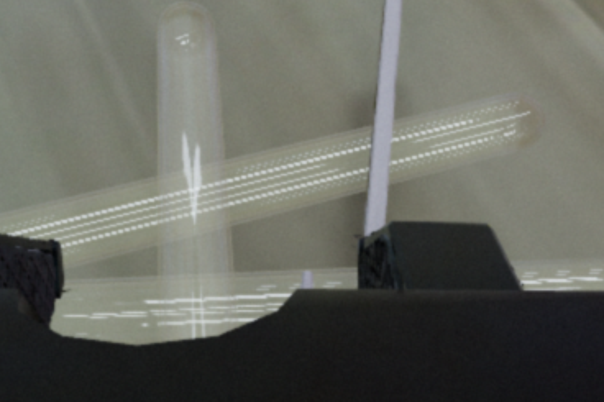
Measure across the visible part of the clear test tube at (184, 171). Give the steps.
True span ≈ 1.4 cm
Edge pixels: (157, 172), (226, 170)
Span in the image = √((226 − 157)² + (172 − 170)²) = 69 px
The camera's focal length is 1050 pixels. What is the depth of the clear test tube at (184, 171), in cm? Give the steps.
Depth = focal length × true span / span in the image = 1050 × 1.4 / 69 = 21.3 cm
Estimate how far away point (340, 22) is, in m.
0.28
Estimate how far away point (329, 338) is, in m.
0.02
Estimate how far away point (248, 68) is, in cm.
26.8
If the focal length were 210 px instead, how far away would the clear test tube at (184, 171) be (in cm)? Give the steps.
Depth = focal length × true span / span in the image = 210 × 1.4 / 69 = 4.3 cm
